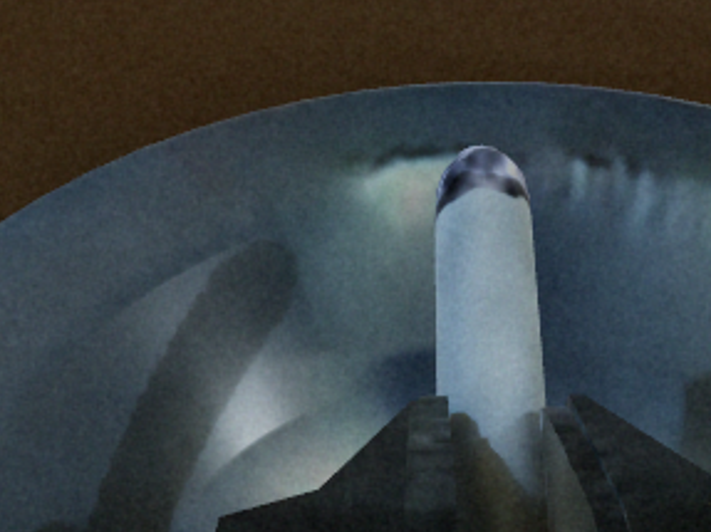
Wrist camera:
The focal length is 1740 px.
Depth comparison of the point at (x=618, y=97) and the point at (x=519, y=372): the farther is the point at (x=618, y=97).
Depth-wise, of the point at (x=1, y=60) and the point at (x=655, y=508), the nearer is the point at (x=655, y=508).
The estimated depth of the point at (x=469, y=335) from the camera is 0.13 m.
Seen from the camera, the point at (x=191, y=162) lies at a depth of 0.17 m.
